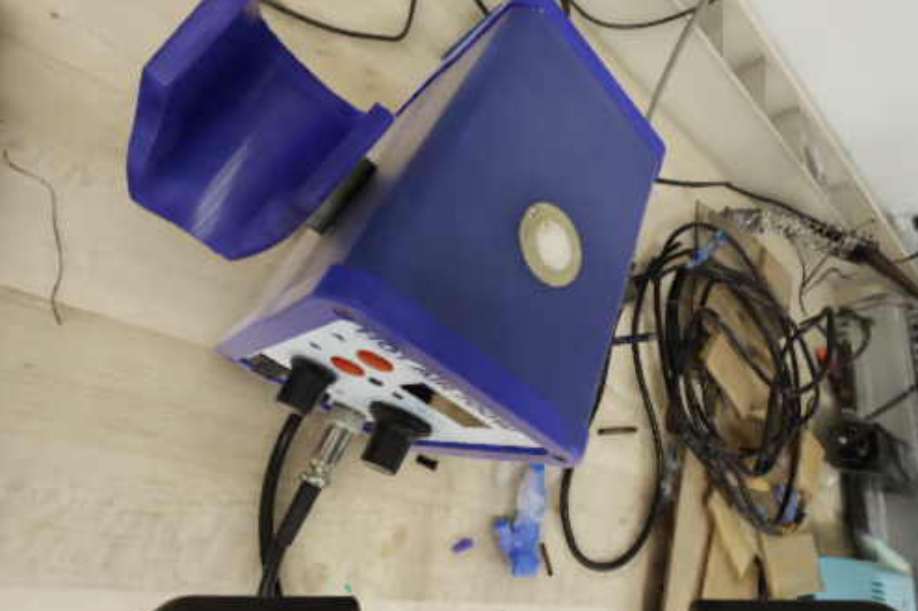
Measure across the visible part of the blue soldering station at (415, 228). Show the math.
Real span ≈ 16.3 cm
Edge pixels: (146, 211), (636, 242)
Span in the image = √((636 - 146)² + (242 - 211)²) = 491 px
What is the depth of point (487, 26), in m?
0.19
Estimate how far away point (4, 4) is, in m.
0.19
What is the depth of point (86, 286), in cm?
18.7
